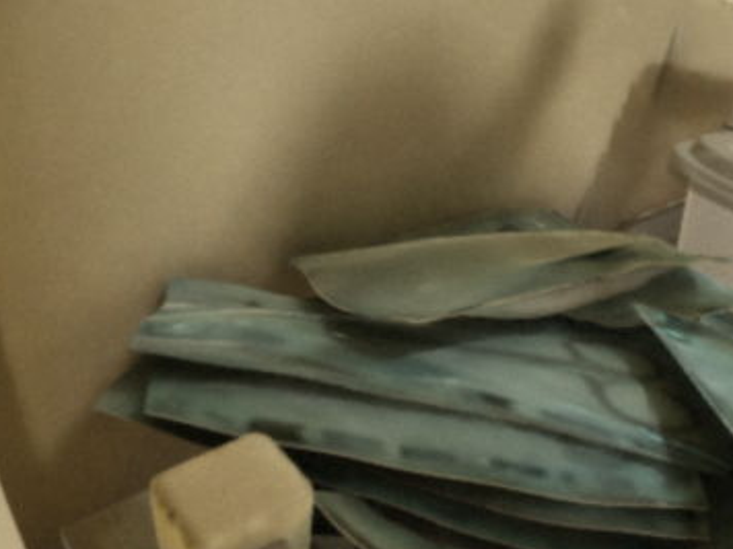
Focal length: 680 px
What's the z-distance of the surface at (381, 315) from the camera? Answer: 17.1 centimetres.
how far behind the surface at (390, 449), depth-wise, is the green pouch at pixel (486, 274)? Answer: 3.8 centimetres.
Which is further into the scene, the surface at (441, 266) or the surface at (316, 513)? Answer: The surface at (441, 266).
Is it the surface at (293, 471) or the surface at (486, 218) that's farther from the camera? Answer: The surface at (486, 218).
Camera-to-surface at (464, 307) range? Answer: 17.6 centimetres.
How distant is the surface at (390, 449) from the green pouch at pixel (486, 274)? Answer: 6.4 centimetres.
